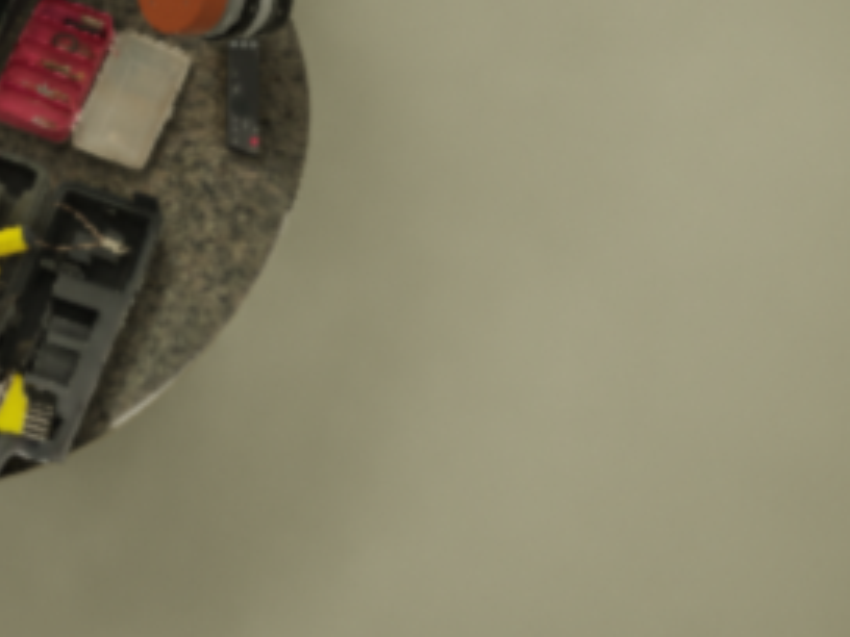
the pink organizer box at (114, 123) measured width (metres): 0.2
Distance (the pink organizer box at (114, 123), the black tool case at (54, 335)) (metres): 0.3
